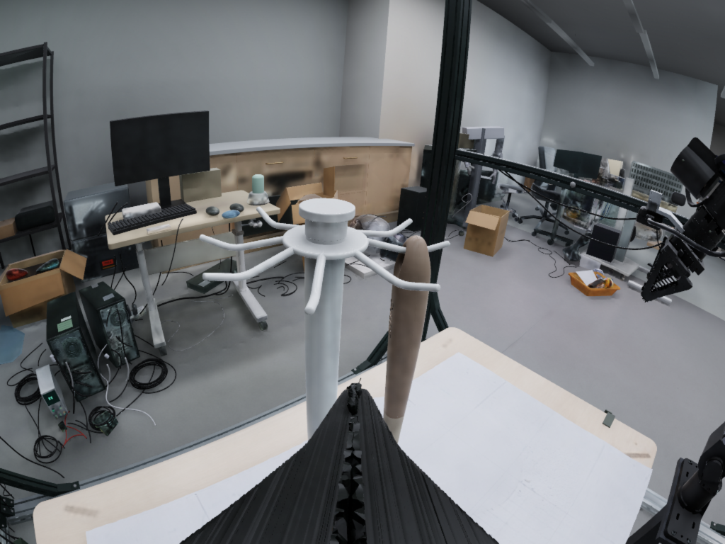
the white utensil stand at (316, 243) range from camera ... 15.1 centimetres
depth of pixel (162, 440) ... 110.6 centimetres
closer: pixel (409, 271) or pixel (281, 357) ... pixel (409, 271)
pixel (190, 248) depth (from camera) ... 179.1 centimetres
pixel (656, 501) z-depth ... 82.7 centimetres
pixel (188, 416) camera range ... 124.1 centimetres
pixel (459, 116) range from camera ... 130.3 centimetres
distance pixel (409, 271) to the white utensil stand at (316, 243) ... 4.5 centimetres
